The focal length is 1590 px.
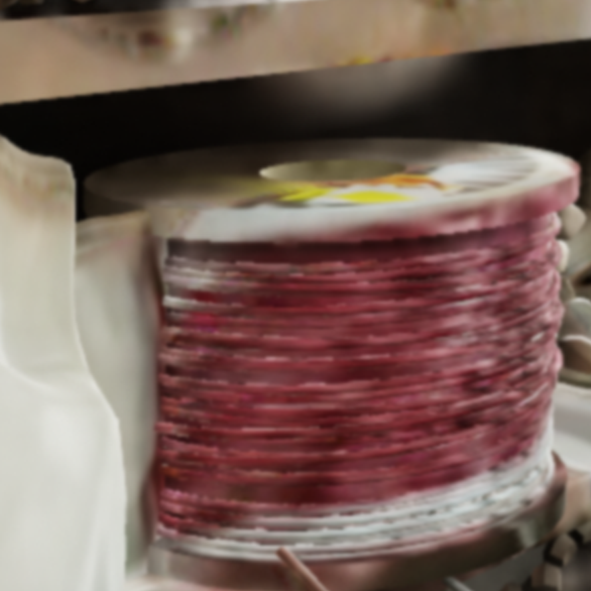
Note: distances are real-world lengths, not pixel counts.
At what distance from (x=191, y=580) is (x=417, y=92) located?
9.10 inches

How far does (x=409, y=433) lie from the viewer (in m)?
0.39

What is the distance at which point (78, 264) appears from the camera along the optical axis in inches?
14.63

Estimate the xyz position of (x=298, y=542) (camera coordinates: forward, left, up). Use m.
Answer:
(0.388, -0.001, -0.061)

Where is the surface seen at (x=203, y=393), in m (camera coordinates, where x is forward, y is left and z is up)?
(0.389, 0.022, -0.024)

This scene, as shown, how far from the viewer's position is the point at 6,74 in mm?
303

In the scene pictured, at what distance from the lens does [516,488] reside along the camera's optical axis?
40.5 cm

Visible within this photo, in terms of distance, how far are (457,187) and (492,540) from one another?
0.291 feet

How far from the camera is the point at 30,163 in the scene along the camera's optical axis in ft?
1.08

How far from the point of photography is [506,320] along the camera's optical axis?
15.43 inches

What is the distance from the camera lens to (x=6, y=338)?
13.32 inches

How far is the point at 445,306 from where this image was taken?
0.38 meters

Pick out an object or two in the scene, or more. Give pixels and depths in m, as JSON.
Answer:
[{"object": "red wire spool", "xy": [393, 437], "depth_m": 0.384}]

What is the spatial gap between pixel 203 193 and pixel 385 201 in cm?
5.0
